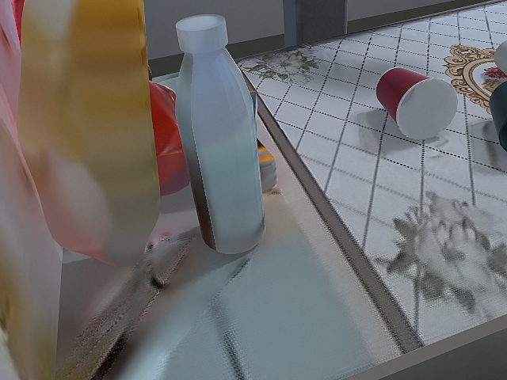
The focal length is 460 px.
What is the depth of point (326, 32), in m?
1.22
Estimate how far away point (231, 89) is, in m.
0.40
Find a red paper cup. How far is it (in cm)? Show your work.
Location: (421, 115)
Edges: (375, 94), (453, 117)
Size in the image = √((453 − 375)² + (117 − 94)²) = 81 px
True size ≈ 12.0 cm
Depth = focal length × true size / size in the image = 460 × 12.0 / 81 = 68.1 cm
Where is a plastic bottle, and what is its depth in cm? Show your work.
Location: (238, 204)
Edges: (184, 156), (257, 144)
Size in the image = √((257 − 184)² + (156 − 144)²) = 74 px
True size ≈ 7.1 cm
Depth = focal length × true size / size in the image = 460 × 7.1 / 74 = 44.1 cm
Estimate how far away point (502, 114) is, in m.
0.59
